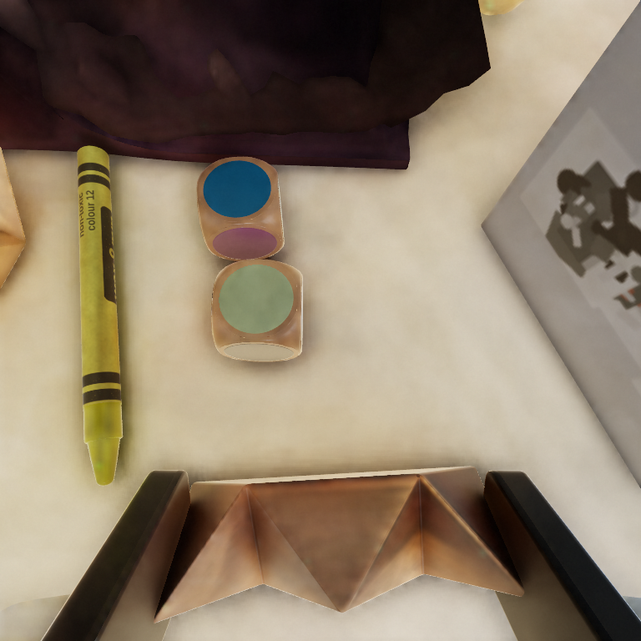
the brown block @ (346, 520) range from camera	7.2 cm.
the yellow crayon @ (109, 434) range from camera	9.3 cm.
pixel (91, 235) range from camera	10.7 cm.
